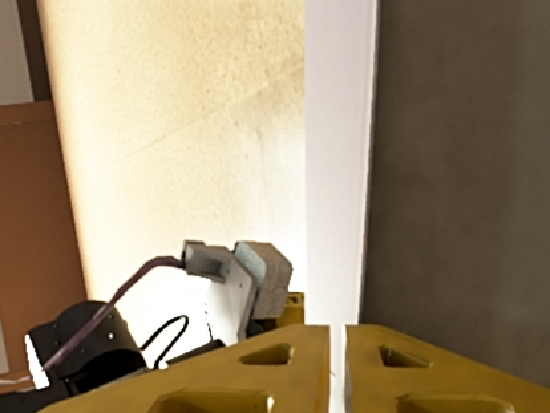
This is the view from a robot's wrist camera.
How much more remote from the camera is the spot at <178, 218> than the spot at <102, 377> in cm? Leave out the unit. 103.9
In this picture, how far from the camera is the spot at <157, 16> in cm? Leave out the unit. 145.5
Identify whichever of the spot at <243, 274> and the spot at <195, 183> lies farther from the camera. spot at <195, 183>
How far away does the spot at <283, 51> sit from the point where this was shot in cm? Leave out the unit. 92.9
Measure the straight-line distance from the spot at <157, 16> to the spot at <195, 183>. Report lengths in cm. Leave out the unit. 34.1
